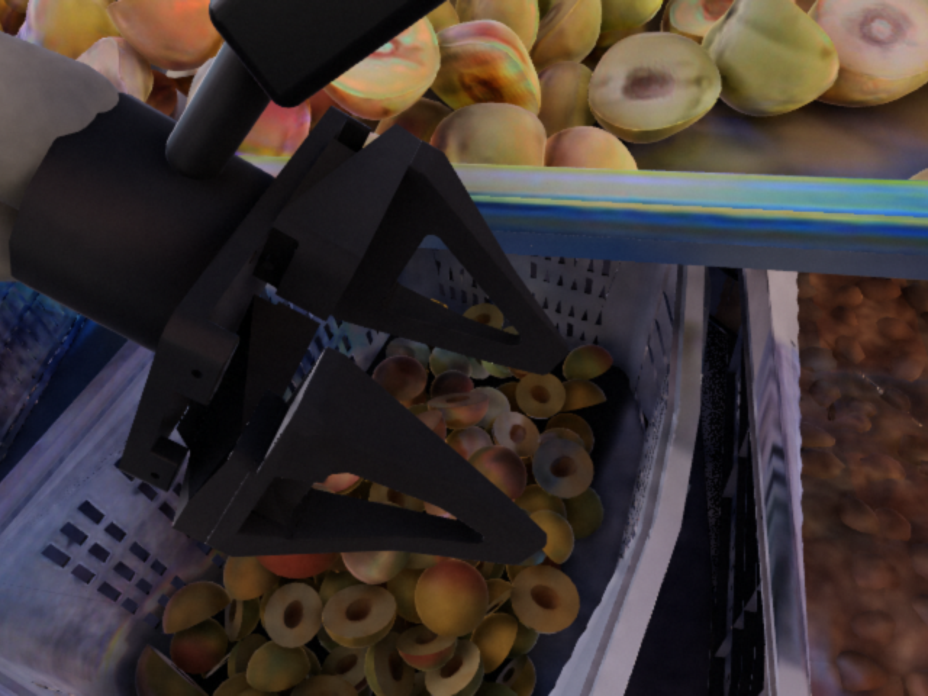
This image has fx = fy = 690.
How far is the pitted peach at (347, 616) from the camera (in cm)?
51.3
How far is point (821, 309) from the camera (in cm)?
62.2
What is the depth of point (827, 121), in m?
0.35
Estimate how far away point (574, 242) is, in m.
0.31
